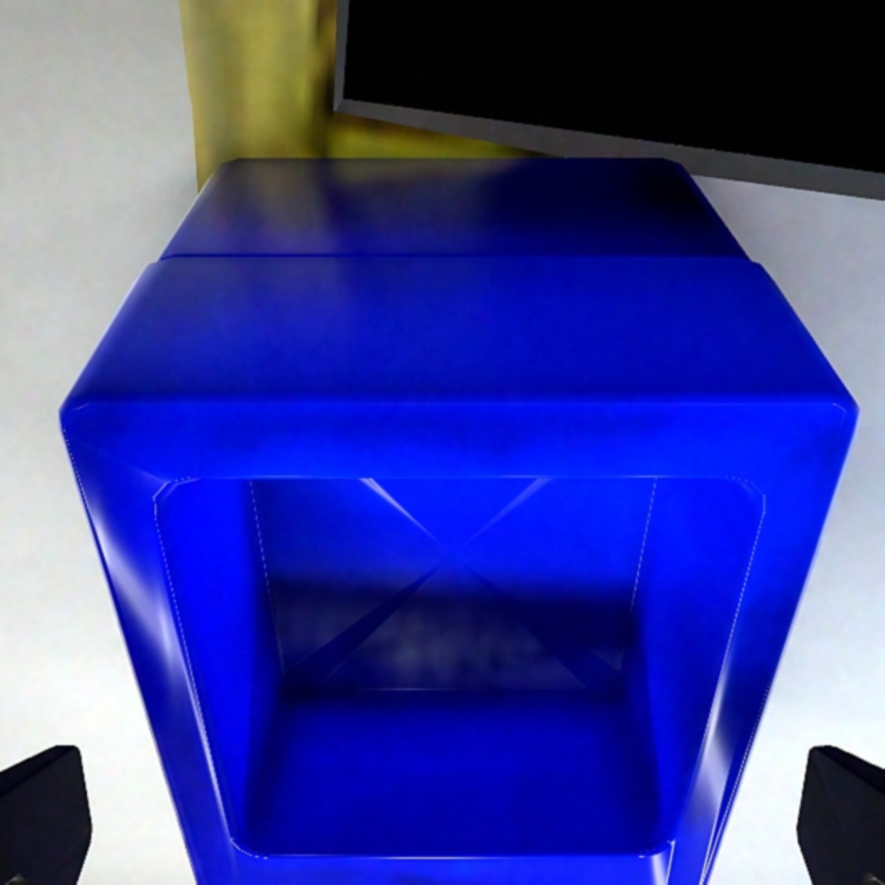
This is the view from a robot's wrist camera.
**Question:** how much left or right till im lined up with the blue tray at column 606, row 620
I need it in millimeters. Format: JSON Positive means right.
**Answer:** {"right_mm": 26}

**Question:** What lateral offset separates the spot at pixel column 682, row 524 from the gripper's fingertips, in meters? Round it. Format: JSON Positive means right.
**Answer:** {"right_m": 0.03}

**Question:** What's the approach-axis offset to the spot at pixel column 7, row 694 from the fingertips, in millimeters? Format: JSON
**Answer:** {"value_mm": 92}

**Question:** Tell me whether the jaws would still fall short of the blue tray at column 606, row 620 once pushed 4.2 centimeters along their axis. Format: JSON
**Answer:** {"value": false}

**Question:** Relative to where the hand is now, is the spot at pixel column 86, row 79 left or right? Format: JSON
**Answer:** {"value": "left"}

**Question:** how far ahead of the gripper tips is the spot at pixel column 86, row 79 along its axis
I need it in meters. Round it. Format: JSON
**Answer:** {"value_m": 0.05}

